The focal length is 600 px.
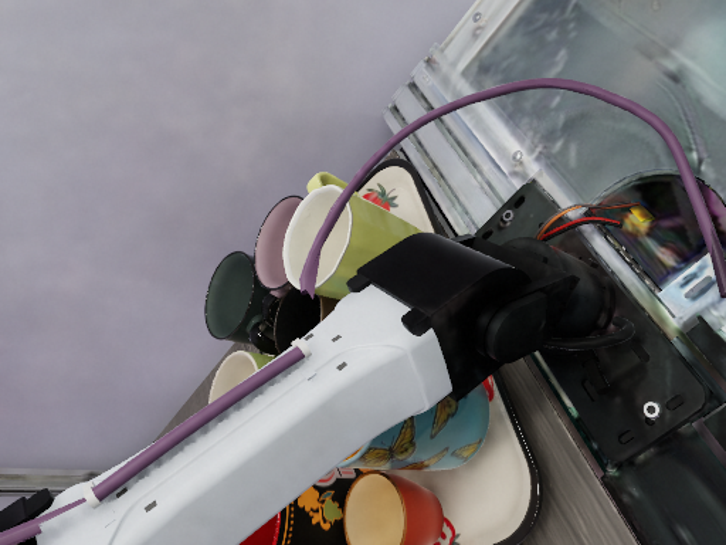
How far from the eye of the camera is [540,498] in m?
0.381

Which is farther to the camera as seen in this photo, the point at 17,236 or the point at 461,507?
the point at 17,236

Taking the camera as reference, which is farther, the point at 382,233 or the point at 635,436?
the point at 382,233

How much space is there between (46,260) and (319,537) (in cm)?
41.0

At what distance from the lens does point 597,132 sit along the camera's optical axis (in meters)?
0.427

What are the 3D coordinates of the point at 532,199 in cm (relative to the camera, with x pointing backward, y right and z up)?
(-44.3, 12.5, 5.4)

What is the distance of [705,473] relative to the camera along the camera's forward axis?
0.329 m

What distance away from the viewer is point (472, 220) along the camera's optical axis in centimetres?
51.3

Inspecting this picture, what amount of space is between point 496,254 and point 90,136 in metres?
0.394

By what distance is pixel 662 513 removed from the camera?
1.116ft

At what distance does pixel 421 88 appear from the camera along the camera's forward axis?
592 millimetres

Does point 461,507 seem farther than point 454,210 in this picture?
No

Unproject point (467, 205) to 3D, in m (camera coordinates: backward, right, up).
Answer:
(-0.510, 0.089, 0.057)

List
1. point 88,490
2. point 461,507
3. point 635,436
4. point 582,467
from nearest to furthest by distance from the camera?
point 88,490 → point 635,436 → point 582,467 → point 461,507

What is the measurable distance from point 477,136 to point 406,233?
112 millimetres

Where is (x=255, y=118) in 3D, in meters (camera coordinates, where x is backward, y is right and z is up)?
(-0.591, -0.106, 0.152)

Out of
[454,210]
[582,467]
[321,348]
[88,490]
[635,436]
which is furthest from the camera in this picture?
[454,210]

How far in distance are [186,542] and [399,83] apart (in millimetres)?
489

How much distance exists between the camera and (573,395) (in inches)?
15.10

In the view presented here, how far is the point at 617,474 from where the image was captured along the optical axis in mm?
364

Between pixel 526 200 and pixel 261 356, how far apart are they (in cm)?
25.5

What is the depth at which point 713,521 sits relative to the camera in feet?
1.052

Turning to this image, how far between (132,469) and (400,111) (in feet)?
1.474
